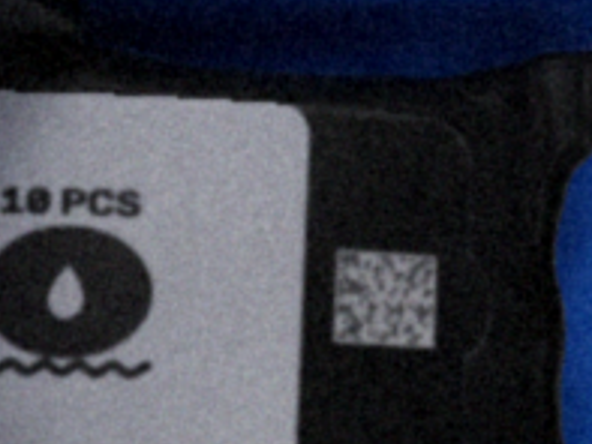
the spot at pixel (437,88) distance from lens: 19 cm
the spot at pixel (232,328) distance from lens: 18 cm
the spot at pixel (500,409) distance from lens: 18 cm
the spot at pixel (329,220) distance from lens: 18 cm
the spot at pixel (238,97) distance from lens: 19 cm
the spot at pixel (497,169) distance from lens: 19 cm
